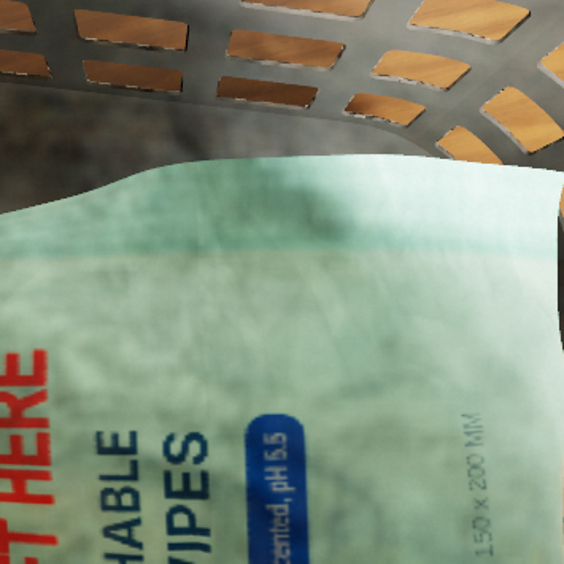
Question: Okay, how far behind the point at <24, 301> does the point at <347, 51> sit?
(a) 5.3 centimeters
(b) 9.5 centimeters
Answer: b

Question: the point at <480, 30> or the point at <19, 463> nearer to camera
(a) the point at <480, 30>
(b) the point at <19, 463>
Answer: b

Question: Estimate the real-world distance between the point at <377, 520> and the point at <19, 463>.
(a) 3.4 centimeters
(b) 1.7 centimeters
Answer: a

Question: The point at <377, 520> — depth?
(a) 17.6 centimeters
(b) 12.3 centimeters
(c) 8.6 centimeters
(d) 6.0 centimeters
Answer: d

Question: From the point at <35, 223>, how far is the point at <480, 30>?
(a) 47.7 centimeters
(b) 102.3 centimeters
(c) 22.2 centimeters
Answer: c

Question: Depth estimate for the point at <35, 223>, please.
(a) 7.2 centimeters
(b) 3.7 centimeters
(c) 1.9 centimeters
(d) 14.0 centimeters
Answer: a

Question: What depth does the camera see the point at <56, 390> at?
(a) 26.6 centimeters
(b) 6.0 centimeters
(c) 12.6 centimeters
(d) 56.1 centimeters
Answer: b

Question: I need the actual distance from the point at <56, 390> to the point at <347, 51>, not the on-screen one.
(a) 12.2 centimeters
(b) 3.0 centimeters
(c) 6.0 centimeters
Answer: a

